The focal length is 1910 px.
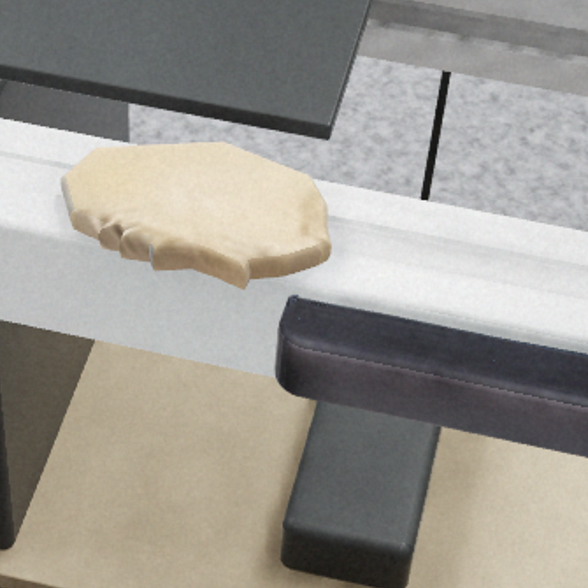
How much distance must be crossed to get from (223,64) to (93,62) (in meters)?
0.018

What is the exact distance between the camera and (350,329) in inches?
9.54

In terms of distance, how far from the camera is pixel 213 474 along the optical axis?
36.05 inches

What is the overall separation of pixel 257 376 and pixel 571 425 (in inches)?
28.40

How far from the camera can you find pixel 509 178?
1.192 meters

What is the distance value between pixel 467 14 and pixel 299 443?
0.639 metres

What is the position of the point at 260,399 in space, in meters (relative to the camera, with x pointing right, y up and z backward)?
(-0.017, -0.052, -0.949)

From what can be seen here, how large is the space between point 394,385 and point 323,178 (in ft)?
3.104

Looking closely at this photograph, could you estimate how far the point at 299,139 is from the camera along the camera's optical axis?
1207mm

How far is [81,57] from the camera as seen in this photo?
269 millimetres

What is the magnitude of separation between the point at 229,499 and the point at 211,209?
668mm

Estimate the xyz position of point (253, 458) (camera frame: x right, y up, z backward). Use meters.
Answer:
(-0.020, -0.080, -0.923)

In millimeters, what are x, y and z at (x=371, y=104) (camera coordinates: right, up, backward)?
(50, 122, -1232)

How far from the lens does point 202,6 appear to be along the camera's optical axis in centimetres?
27.8

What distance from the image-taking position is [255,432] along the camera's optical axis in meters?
0.934

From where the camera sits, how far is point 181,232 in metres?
0.244

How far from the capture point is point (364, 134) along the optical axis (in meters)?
1.213
